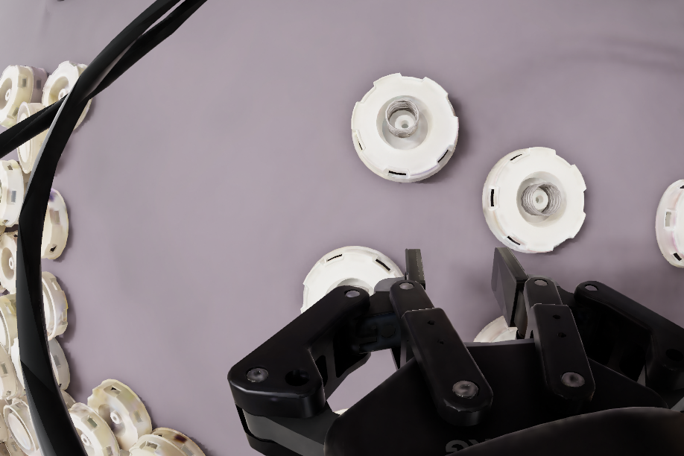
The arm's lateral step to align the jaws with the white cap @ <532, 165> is 5.0 cm to the right.
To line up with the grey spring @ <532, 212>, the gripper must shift right.
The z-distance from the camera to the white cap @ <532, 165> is 20.3 cm.
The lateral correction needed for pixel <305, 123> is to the left.
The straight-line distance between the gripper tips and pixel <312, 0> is 20.3 cm.
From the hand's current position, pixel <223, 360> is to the left.
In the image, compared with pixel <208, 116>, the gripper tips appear lower.
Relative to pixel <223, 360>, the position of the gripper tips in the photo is higher.
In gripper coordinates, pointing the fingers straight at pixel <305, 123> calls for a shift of 8.8 cm to the left and 6.3 cm up.
